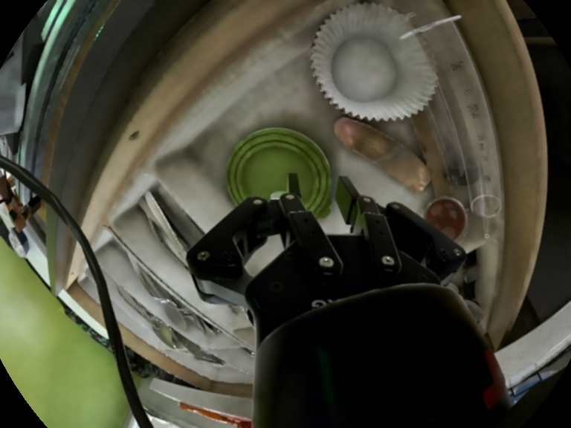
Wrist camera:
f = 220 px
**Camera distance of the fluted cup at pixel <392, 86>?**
Looking through the camera, the fluted cup at pixel <392, 86> is about 12.1 centimeters away.

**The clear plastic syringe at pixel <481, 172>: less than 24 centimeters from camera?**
yes

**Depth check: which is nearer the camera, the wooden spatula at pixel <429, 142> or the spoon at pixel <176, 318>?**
In the comparison between the wooden spatula at pixel <429, 142> and the spoon at pixel <176, 318>, the closer to the camera is the wooden spatula.

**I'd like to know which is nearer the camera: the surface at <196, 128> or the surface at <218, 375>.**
Depth-wise, of the surface at <196, 128> and the surface at <218, 375>, the nearer is the surface at <196, 128>.

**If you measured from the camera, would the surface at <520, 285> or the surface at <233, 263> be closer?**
Of the surface at <520, 285> and the surface at <233, 263>, the shallower in depth is the surface at <233, 263>.

